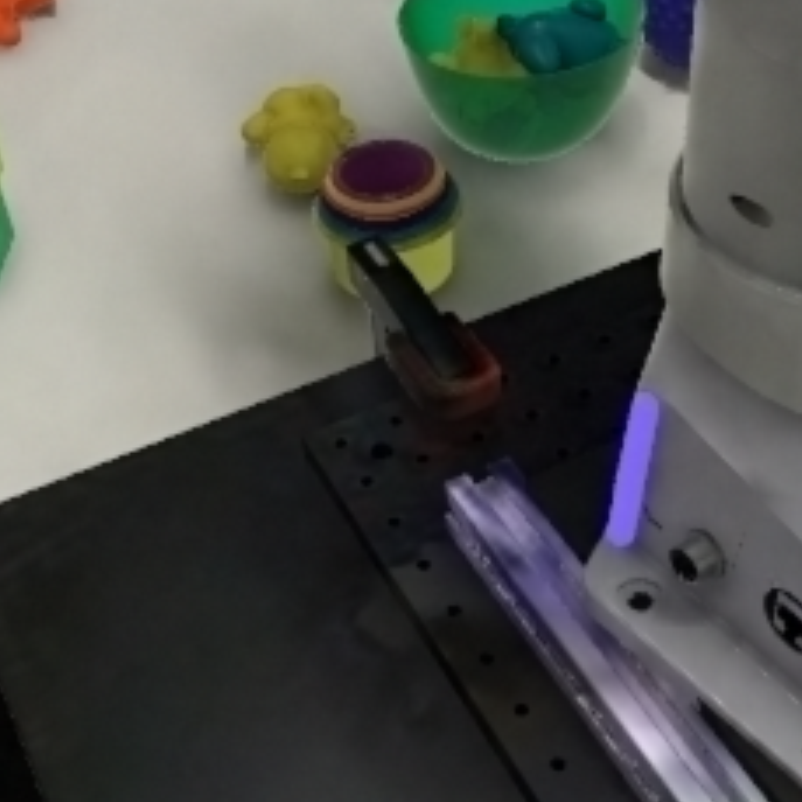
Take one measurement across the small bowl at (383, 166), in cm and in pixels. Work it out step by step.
Actual size ≈ 5.8 cm
Opposite edges: (330, 171), (434, 171)
Apparent size = 434 - 330 = 104 px
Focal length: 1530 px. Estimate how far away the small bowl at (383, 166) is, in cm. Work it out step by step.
Depth = focal length · actual size / apparent size = 1530 · 5.8 / 104 = 85.3 cm
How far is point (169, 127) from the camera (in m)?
1.03
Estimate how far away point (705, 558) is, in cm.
48.4
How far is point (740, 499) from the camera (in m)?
0.46
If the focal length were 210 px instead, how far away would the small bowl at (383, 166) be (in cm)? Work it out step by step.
Depth = focal length · actual size / apparent size = 210 · 5.8 / 104 = 11.7 cm
